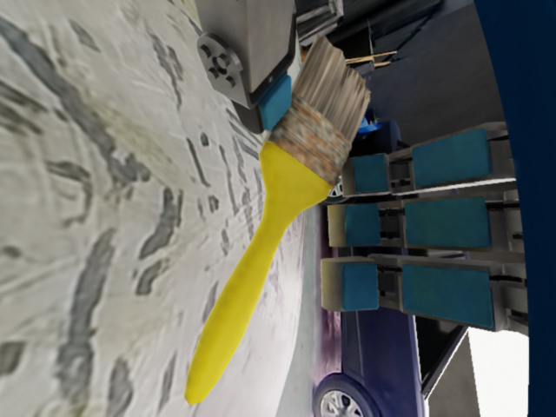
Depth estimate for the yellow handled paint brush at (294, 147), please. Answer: I'd estimate 0.117 m.
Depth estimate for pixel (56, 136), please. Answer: I'd estimate 0.129 m.
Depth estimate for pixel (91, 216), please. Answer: I'd estimate 0.140 m.
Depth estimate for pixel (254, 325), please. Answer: I'd estimate 0.271 m.
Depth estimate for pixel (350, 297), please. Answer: I'd estimate 0.106 m.
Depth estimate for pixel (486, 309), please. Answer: I'd estimate 0.088 m.
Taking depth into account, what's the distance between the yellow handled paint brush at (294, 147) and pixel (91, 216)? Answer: That's roughly 0.137 m.
